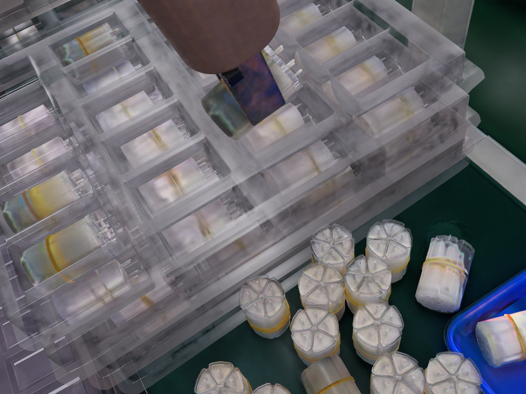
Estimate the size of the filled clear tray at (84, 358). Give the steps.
Physical size ≈ 43.2 cm
Edges: (53, 370), (479, 115)
Apparent size = √((479 - 53)² + (370 - 115)²) = 496 px
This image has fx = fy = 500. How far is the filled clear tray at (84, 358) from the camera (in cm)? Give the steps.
Distance = focal length × physical size / apparent size = 500 × 43.2 / 496 = 43.5 cm
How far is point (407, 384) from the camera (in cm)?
37.4
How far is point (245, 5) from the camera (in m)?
0.19
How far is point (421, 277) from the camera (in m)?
0.45
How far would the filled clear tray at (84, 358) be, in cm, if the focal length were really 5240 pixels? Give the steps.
Distance = focal length × physical size / apparent size = 5240 × 43.2 / 496 = 456.4 cm
